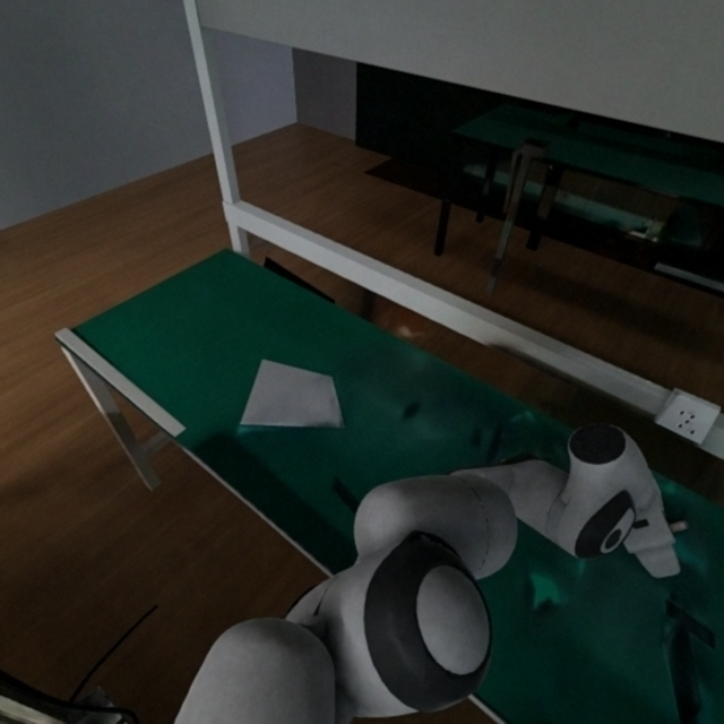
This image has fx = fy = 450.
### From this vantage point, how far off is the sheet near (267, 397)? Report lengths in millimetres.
1015

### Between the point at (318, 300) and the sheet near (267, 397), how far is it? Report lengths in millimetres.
368

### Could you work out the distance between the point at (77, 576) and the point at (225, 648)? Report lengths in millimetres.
1456

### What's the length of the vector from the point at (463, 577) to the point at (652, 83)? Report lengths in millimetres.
673

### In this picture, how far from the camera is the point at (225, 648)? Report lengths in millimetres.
305

